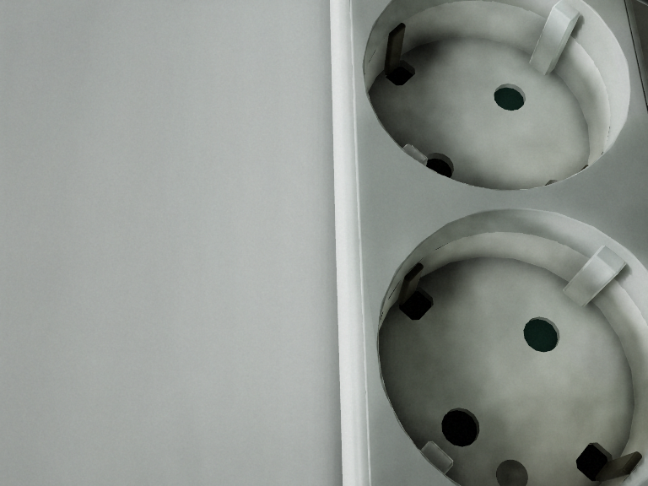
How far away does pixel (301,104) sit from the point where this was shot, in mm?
160 millimeters
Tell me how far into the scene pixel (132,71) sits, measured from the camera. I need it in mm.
163 millimeters
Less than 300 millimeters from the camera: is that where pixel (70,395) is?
yes
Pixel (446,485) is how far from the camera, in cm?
9.0 centimeters
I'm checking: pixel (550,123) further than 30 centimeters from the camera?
no
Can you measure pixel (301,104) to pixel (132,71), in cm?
3.7 centimeters
